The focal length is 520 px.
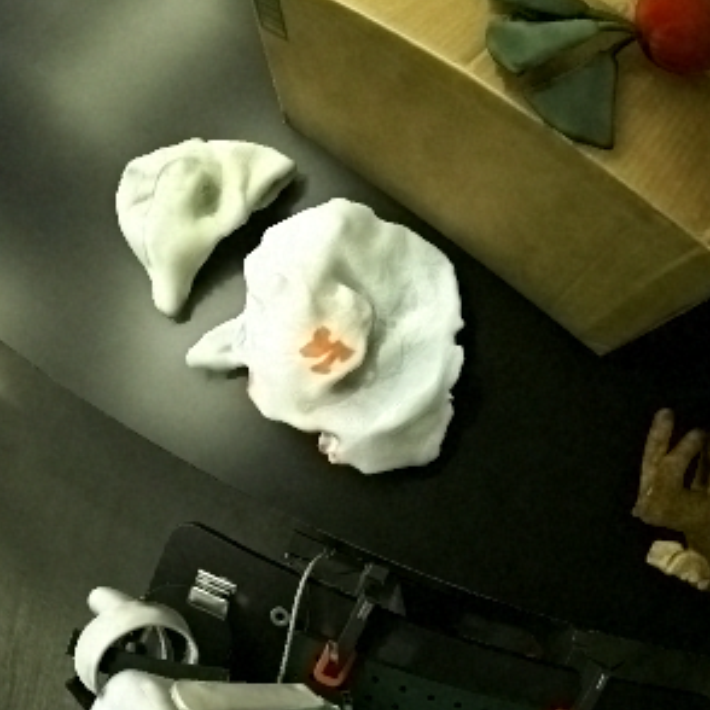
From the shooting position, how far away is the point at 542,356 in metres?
0.524

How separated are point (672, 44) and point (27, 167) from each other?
78.6cm

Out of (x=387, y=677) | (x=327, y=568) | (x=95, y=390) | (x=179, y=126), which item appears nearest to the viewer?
(x=387, y=677)

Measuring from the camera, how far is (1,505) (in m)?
1.280

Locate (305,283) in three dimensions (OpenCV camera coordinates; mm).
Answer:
(-46, -65, 483)

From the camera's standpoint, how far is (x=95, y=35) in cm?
68.2

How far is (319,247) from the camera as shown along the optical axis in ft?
1.633

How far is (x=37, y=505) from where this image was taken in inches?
50.08

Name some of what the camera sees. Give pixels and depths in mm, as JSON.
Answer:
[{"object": "crumpled cloth", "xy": [189, 220], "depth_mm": 519}]

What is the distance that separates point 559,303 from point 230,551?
0.397m

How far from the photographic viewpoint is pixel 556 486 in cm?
49.5

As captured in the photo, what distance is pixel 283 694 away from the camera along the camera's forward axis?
1.044 ft

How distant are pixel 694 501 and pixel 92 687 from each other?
55.2 cm

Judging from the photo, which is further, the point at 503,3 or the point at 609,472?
the point at 609,472

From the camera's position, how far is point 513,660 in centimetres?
42.0

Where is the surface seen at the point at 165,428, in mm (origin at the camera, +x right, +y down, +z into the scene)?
(-206, 79, 541)

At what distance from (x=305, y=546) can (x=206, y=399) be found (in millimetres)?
694
